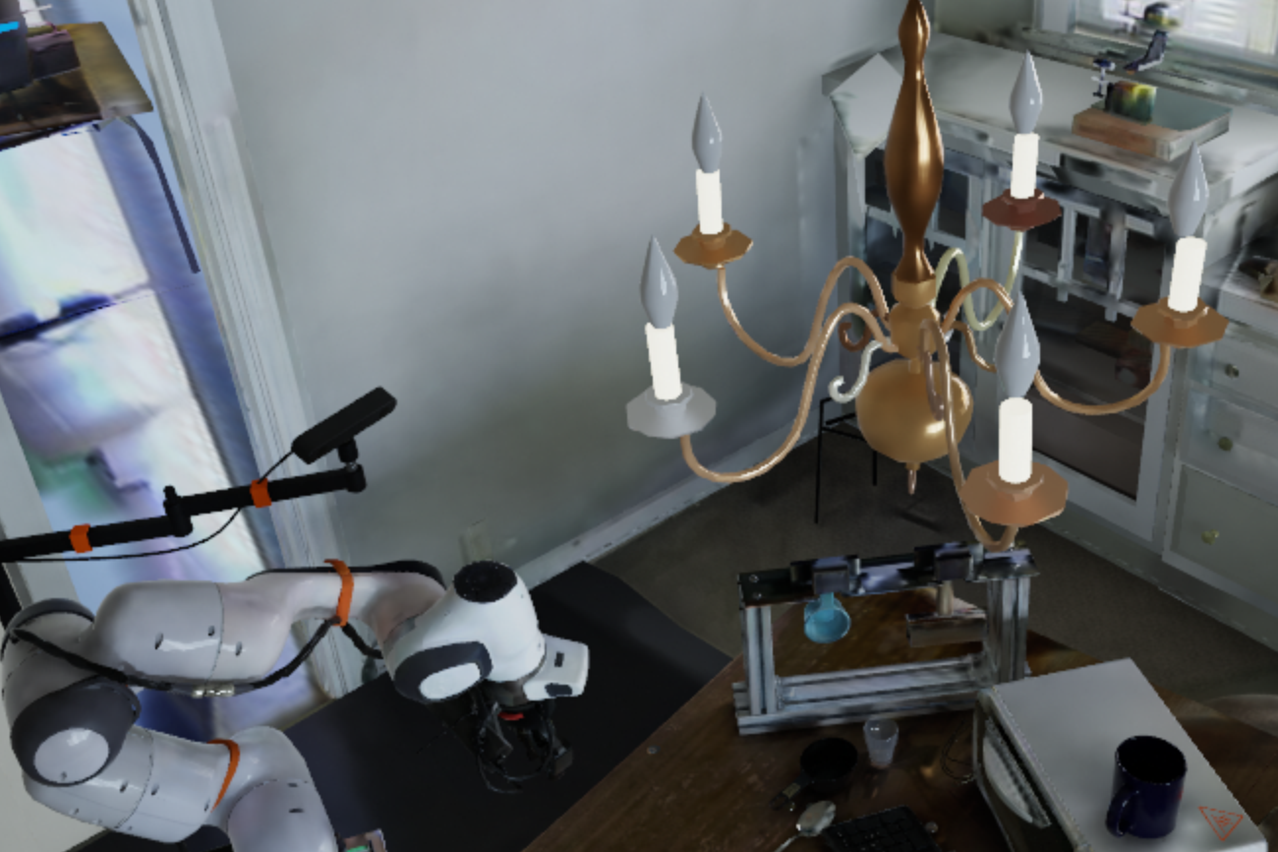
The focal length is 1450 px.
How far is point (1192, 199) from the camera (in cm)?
125.3
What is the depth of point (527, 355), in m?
3.590
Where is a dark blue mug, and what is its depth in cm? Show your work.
Pixel: (1133, 784)
Edges: (1139, 837), (1154, 736)
Apparent size = sqrt((1154 - 1139)^2 + (837 - 736)^2) = 102 px
True size: about 12.6 cm
Distance from the camera = focal length * true size / apparent size = 1450 * 12.6 / 102 = 179.1 cm
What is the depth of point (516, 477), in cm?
372.1
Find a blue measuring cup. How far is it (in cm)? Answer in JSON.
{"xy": [832, 618], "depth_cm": 223.9}
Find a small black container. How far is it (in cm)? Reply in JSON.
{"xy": [816, 772], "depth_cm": 220.4}
